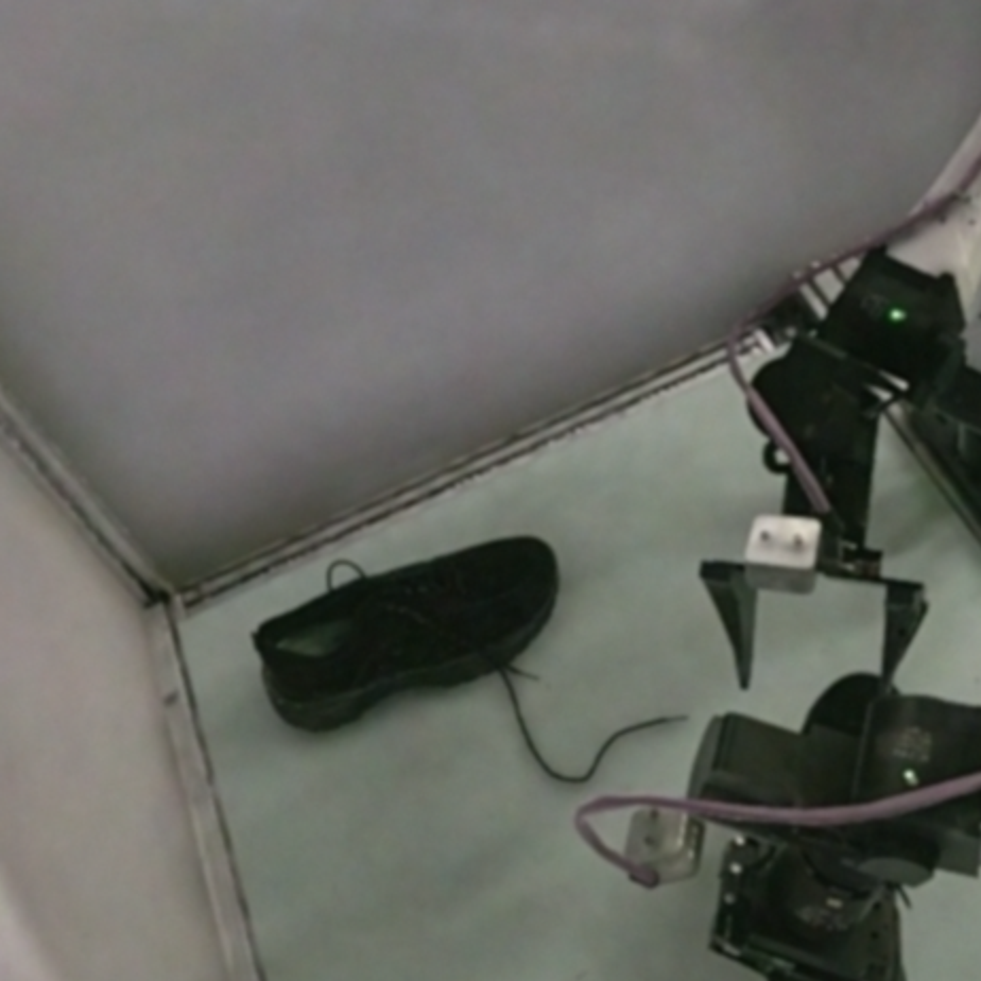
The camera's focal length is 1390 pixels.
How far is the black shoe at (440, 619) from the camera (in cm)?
120.9
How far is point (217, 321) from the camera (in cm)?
119.9
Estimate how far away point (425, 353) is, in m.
1.328
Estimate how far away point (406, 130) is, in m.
1.135
